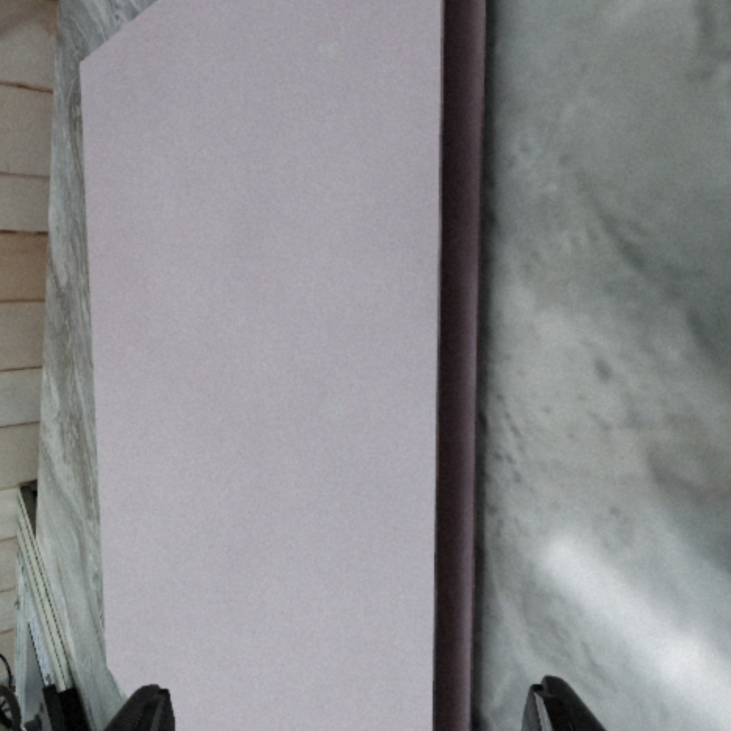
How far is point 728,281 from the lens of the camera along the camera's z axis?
3.94 inches

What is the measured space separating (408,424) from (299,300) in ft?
0.160

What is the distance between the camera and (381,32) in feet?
0.438

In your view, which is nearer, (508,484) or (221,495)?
(508,484)

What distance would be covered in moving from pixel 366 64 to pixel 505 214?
0.152 feet

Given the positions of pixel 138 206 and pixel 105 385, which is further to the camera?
pixel 105 385

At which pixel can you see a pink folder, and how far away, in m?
(224, 217), 0.195 m

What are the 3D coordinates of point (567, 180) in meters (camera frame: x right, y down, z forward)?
(0.038, -0.035, 0.120)

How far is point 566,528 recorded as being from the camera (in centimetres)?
12.9

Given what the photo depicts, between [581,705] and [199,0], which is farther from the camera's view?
[199,0]

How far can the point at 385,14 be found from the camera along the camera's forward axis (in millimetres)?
132

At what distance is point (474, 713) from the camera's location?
15.6cm

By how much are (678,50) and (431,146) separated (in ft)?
0.148

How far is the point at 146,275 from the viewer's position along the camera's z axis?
0.814 ft

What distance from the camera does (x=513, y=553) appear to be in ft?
0.462

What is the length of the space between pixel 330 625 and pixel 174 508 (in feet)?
0.328

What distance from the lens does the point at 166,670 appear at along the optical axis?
0.271 meters

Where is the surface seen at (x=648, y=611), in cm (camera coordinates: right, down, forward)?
(5.0, 4.3, 11.8)
